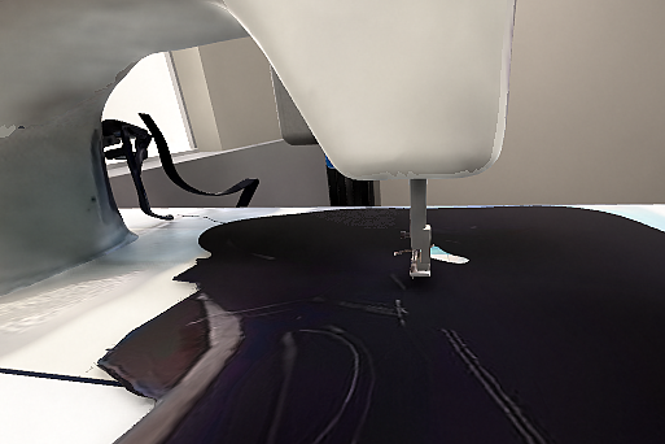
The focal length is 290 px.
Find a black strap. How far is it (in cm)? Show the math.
Position in the image: (141, 134)
Edge pixels: (122, 120), (146, 215)
Size in the image = √((146 − 122)² + (215 − 120)²) = 98 px
Real size ≈ 8.4 cm
Depth = focal length × real size / size in the image = 290 × 8.4 / 98 = 24.9 cm
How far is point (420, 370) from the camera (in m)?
0.106
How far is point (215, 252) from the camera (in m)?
0.227
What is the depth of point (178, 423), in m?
0.090
